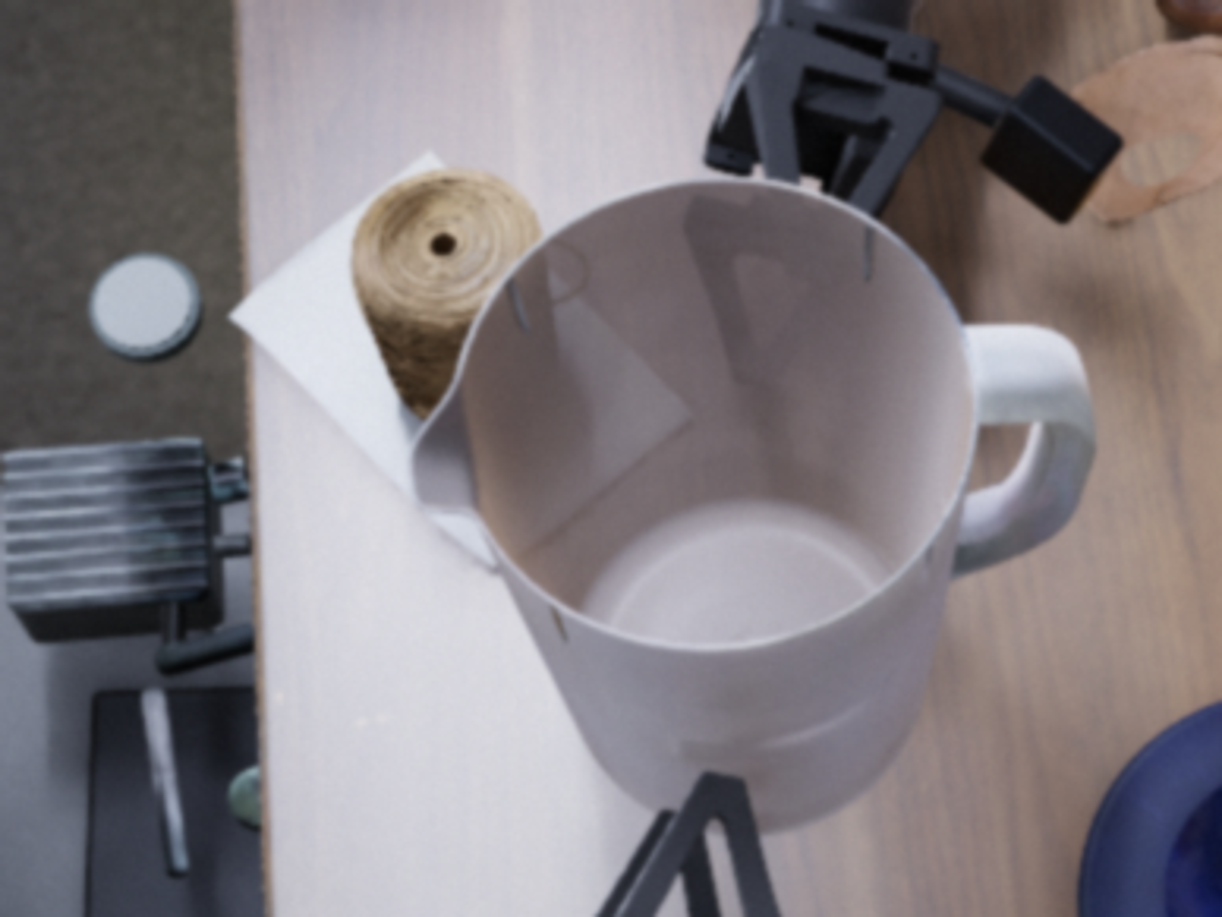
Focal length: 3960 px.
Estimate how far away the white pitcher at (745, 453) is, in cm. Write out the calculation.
Real span ≈ 20.0 cm
Endpoints: (563, 705), (901, 240)
Apparent span = √((901 − 563)² + (705 − 240)²) = 575 px
Depth = focal length × real span ÷ apparent span = 3960 × 20.0 ÷ 575 = 137.7 cm
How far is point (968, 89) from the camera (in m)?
1.442
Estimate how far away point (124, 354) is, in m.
2.132
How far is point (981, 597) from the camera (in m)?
1.493
